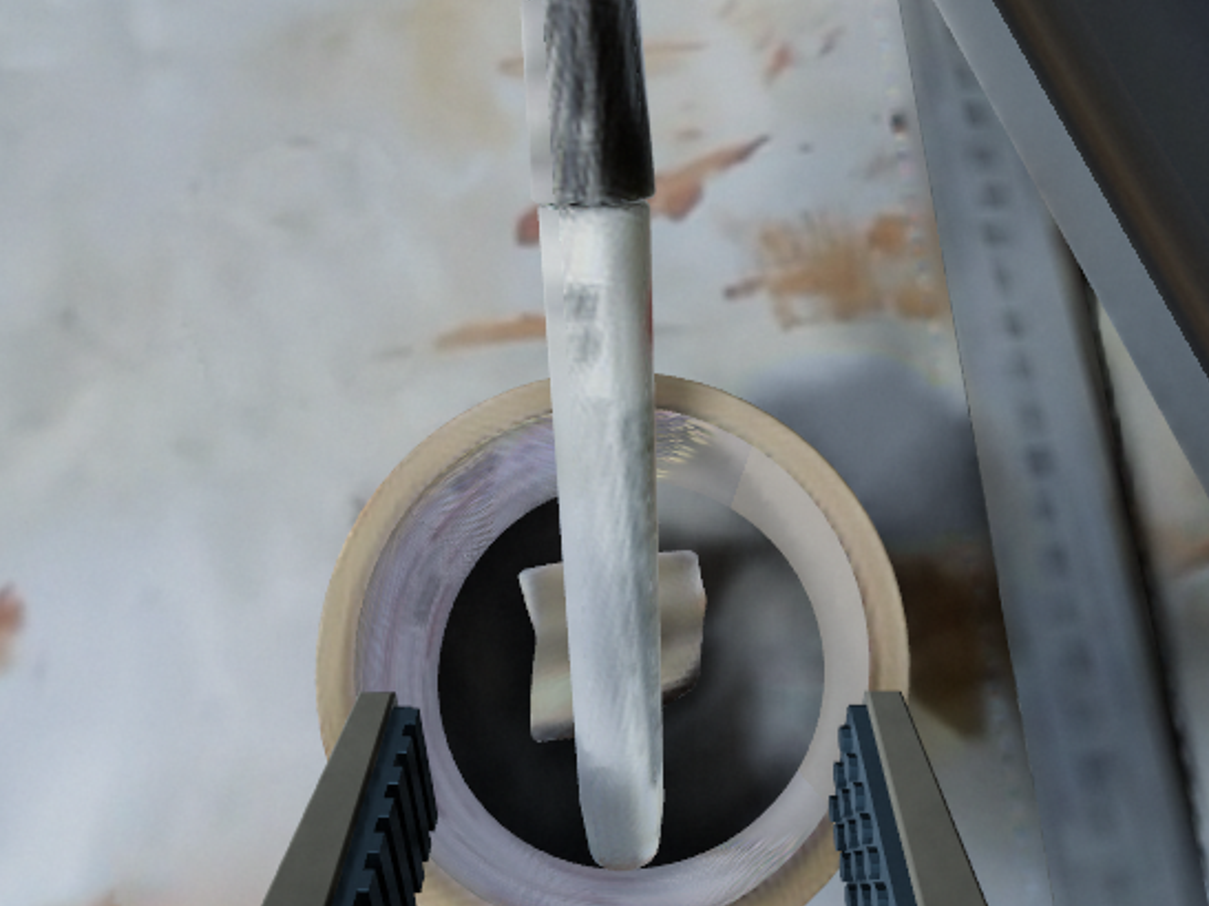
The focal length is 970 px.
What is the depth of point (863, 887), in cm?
10.1
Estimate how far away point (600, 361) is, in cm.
13.4
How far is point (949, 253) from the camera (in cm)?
20.5
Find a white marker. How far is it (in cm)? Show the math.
Pixel: (617, 626)
Endpoints: (554, 432), (656, 426)
Apparent span = √((656 − 554)² + (432 − 426)²) = 102 px
Real span ≈ 1.5 cm
Distance from the camera = focal length × real span / apparent span = 970 × 1.5 / 102 = 14.3 cm
